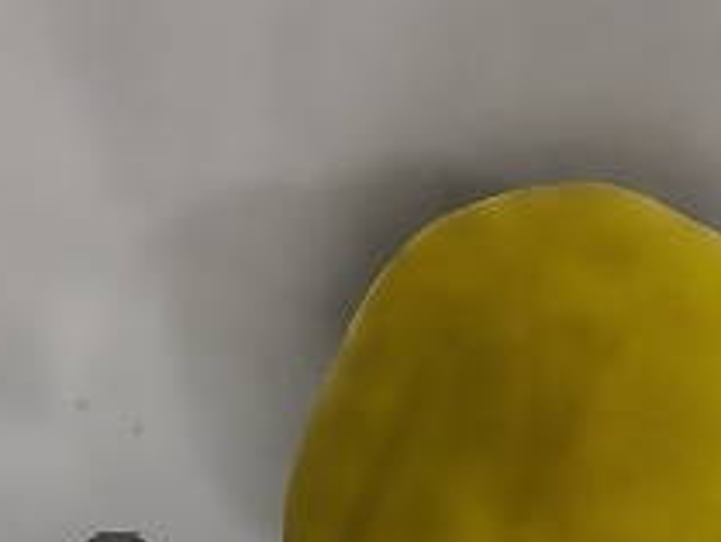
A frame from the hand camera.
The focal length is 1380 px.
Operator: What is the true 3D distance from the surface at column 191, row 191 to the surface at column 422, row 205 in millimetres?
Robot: 25 mm
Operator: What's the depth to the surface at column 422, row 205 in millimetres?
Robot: 144 mm
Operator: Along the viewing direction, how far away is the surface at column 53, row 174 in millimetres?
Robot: 153 mm
